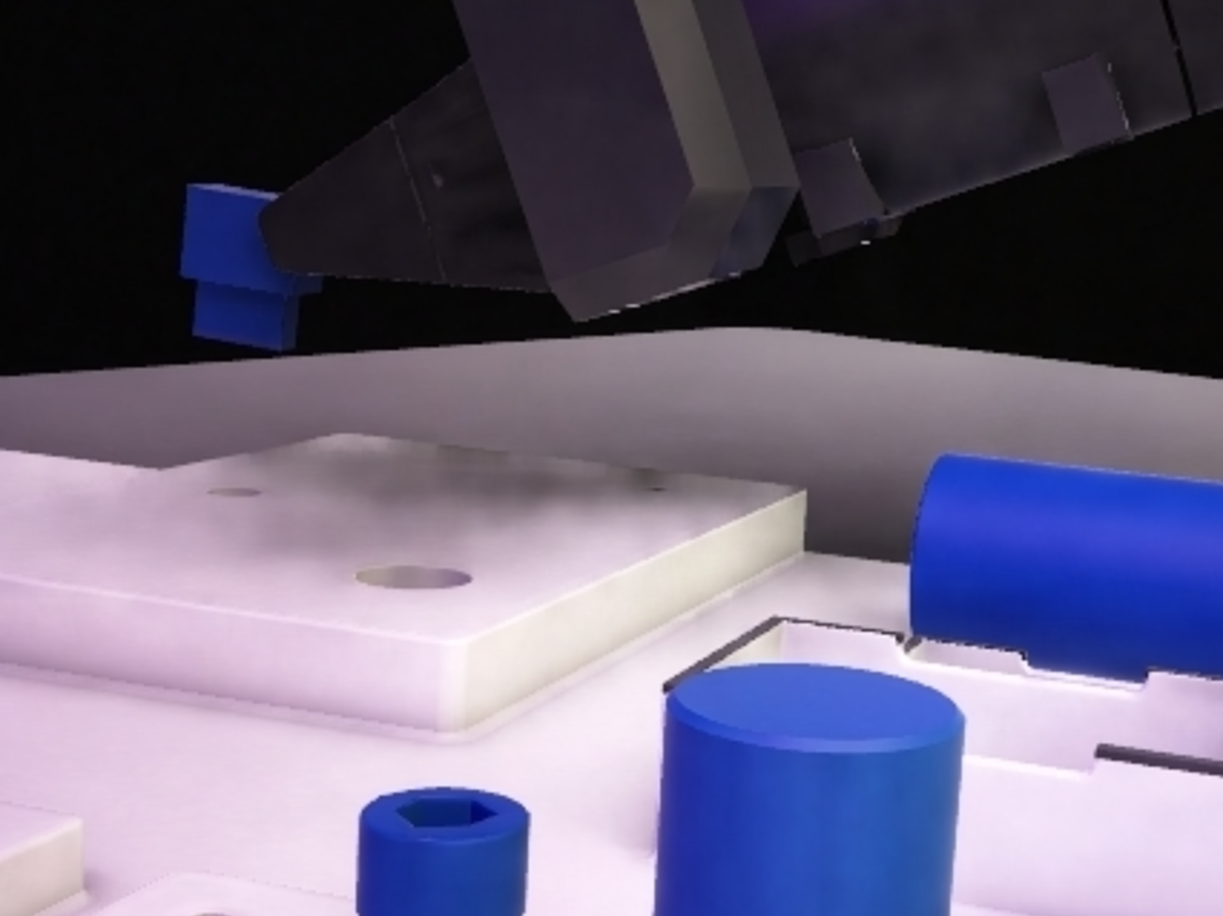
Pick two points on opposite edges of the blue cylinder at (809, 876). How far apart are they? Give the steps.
Real span ≈ 1.6 cm
Endpoints: (654, 868), (952, 885)
Span in the image = √((952 − 654)² + (885 − 868)²) = 298 px
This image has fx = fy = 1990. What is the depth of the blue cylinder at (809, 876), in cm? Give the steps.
Distance = focal length × real span / span in the image = 1990 × 1.6 / 298 = 10.7 cm
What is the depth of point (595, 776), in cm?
24.9
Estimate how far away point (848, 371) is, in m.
0.826
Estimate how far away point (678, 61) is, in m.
0.243
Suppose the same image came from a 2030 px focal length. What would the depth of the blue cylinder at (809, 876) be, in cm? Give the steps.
Distance = focal length × real span / span in the image = 2030 × 1.6 / 298 = 10.9 cm
